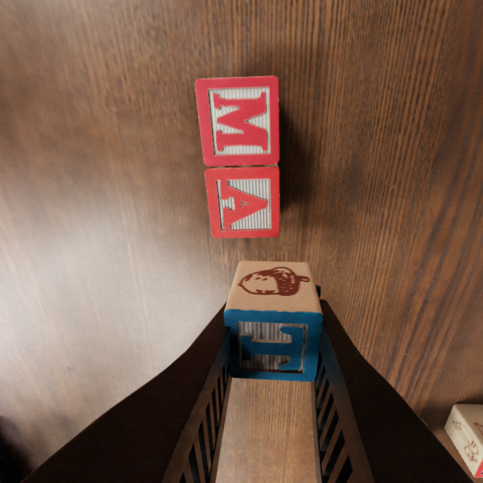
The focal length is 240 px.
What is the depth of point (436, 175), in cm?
12.2
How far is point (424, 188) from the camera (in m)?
0.125
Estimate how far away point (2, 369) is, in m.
0.177
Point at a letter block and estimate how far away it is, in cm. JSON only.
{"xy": [280, 312], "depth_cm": 7.0}
